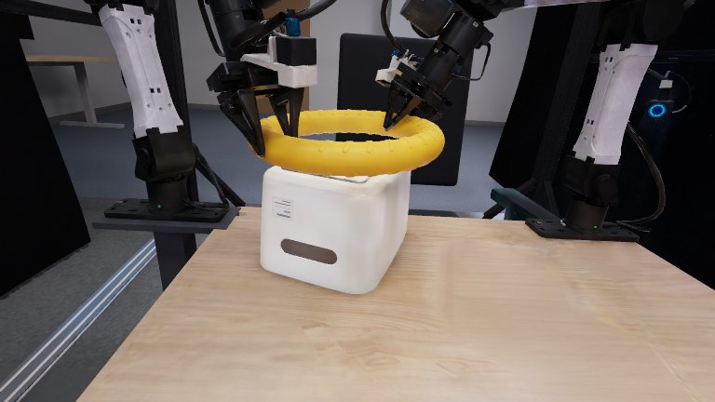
The real-world distance between the point at (460,126) and the yellow ring located at (423,147) is approximately 32 inches.
Of the point at (155,385) and the yellow ring located at (423,147), the lower depth value goes to the point at (155,385).
Depth-wise, of the point at (345,123) and the point at (255,133), the nearer is the point at (255,133).
The estimated depth of the point at (332,121) from the camera is 24 inches.
Of the point at (575,290) and the point at (460,126), nearest the camera position is the point at (575,290).
The point at (553,329) appears at a camera distance of 16 inches.
